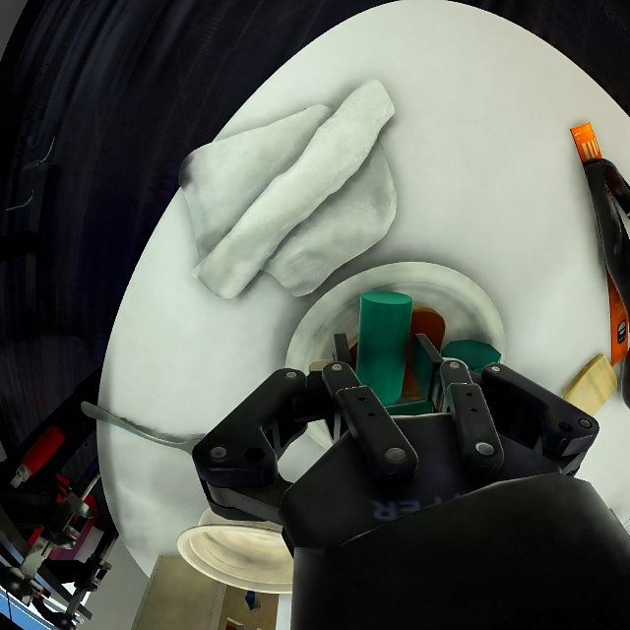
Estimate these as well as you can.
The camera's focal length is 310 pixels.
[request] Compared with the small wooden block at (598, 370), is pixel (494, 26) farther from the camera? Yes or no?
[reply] No
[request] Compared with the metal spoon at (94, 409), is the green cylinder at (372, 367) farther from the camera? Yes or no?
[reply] No
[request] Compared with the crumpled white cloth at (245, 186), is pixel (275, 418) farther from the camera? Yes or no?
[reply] No
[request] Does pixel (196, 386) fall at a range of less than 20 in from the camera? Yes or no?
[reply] Yes
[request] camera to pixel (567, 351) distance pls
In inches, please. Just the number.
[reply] 8.0
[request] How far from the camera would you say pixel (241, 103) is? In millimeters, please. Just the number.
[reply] 774
